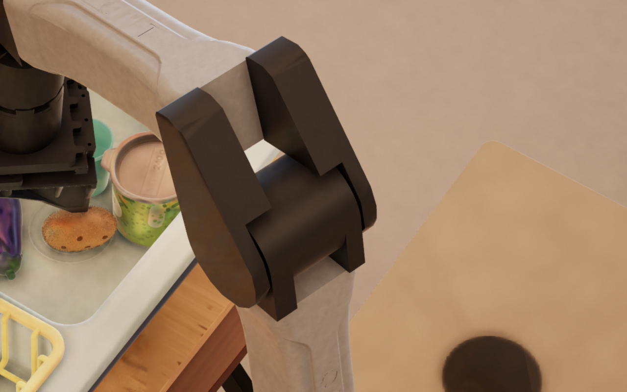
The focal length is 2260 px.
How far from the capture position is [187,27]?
1.294 metres

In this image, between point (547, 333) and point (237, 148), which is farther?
point (547, 333)

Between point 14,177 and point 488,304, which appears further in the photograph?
point 488,304

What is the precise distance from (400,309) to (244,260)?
0.481 metres

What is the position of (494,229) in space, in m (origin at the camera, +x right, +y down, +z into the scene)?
(0.140, 0.026, 1.750)

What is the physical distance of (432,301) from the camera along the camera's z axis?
170.8cm

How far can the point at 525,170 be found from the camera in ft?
5.856

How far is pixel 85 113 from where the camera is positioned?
155.4cm

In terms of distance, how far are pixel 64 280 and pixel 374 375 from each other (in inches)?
9.40

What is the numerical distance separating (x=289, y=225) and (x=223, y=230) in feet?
0.126

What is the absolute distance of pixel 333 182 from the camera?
1263 millimetres

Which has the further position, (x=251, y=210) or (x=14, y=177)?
(x=14, y=177)

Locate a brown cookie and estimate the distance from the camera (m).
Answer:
(76, 235), 1.625 m

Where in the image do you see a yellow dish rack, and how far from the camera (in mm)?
[42,328], 1547 mm

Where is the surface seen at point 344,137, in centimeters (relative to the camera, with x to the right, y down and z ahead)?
(1.7, -3.3, 126.3)

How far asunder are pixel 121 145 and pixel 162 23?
1.166 feet

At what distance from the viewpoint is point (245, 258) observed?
1.235 m

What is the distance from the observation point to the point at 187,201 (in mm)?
1255

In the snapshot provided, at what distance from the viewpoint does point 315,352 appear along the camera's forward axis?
132.1 centimetres
